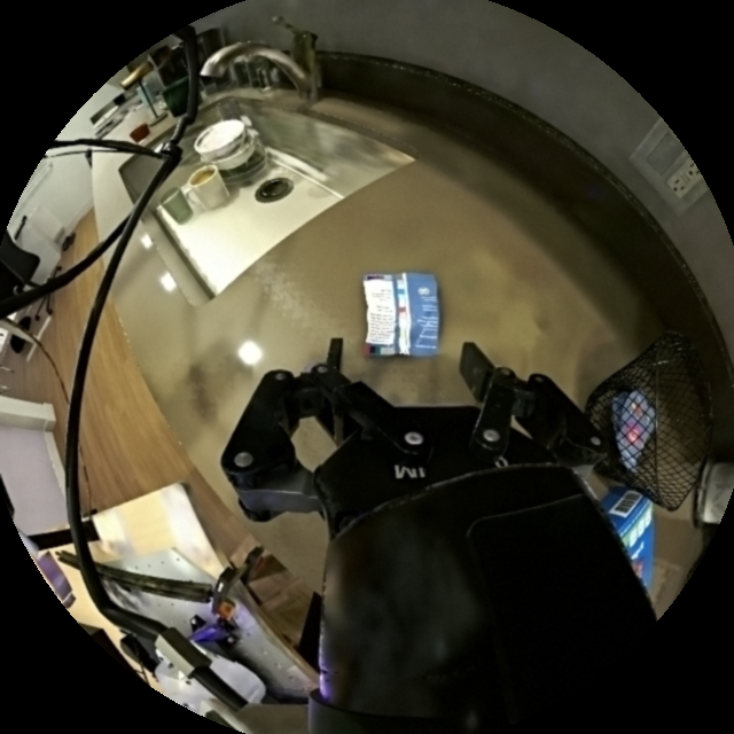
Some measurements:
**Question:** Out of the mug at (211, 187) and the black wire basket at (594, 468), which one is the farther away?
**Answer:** The mug.

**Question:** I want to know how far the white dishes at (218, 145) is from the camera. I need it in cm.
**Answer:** 50.5 centimetres.

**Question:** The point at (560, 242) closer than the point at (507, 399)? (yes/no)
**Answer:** No.

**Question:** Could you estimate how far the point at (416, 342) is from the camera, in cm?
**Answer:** 22.9 centimetres.

